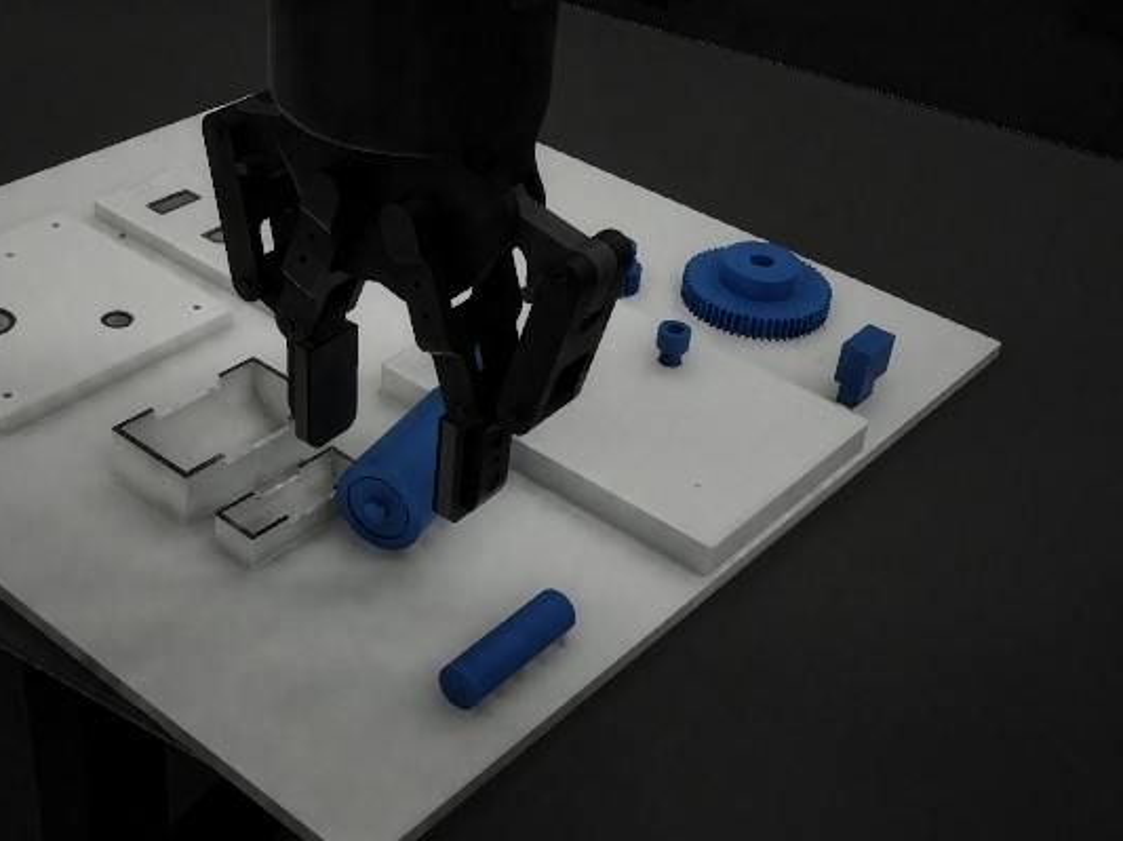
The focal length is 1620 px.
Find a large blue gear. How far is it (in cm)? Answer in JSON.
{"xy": [765, 287], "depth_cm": 66.7}
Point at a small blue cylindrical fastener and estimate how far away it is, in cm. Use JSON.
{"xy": [675, 334], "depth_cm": 61.0}
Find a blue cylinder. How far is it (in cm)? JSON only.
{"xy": [464, 688], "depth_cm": 47.7}
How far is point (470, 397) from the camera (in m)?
0.449
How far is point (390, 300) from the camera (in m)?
0.672
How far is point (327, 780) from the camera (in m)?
0.456
